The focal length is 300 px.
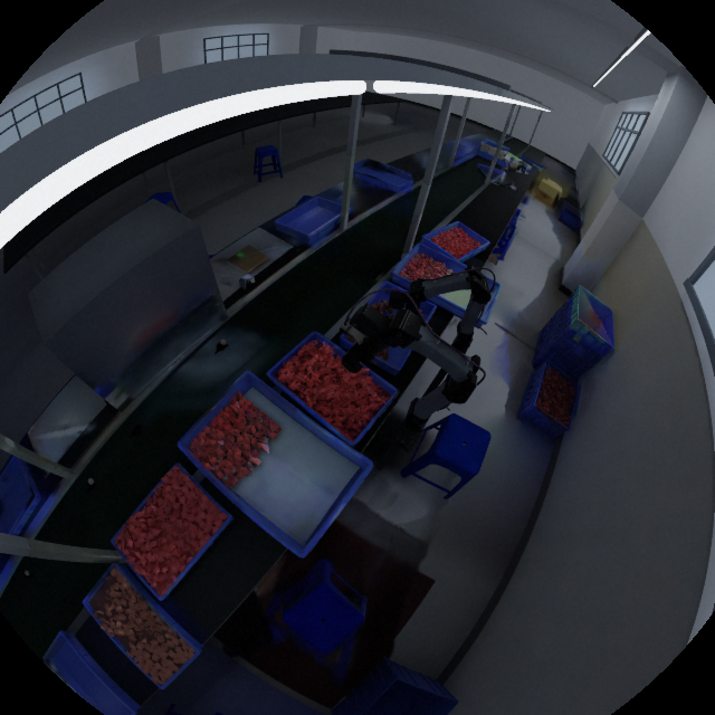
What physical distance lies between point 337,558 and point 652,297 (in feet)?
8.84

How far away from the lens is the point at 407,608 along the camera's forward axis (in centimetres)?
129.8

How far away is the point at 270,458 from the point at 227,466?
151 mm

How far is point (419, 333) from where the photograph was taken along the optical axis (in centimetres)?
70.6

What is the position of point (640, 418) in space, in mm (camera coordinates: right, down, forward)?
(1527, 328, 1094)

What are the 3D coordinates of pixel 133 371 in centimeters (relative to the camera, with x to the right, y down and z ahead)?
(-88.9, 5.5, 96.9)

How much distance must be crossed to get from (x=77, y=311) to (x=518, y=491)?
98.30 inches

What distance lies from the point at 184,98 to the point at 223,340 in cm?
119.4

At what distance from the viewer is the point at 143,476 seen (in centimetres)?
90.6

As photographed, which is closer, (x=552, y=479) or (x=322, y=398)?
(x=322, y=398)

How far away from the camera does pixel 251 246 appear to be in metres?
1.62

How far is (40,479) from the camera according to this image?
0.74 m

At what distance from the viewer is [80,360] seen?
2.357 feet

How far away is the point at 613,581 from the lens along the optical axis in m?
0.65

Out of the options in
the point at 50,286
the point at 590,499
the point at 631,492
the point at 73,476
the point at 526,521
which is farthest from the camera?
the point at 526,521

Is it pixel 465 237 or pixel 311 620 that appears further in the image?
pixel 465 237

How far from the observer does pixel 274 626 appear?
1.17 metres

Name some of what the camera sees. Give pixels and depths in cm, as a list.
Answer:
- blue tray (311, 457): 96.7 cm
- blue crate (587, 339): 181.7 cm
